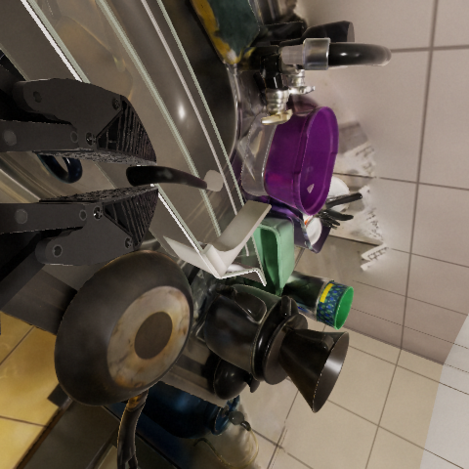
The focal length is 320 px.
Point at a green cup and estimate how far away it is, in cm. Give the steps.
Position in the image: (331, 313)
Endpoints: (327, 325), (341, 283)
Size in the image = √((341 - 327)² + (325 - 283)²) = 44 px
True size ≈ 8.9 cm
Depth = focal length × true size / size in the image = 320 × 8.9 / 44 = 64.7 cm
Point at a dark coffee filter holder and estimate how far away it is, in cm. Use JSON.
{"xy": [302, 361], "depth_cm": 50.1}
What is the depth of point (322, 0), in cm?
46.7
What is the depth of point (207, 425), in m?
1.32
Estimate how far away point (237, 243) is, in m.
0.43
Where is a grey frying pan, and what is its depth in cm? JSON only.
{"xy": [117, 308], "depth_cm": 36.5}
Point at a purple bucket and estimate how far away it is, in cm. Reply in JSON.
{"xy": [311, 135], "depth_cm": 62.6}
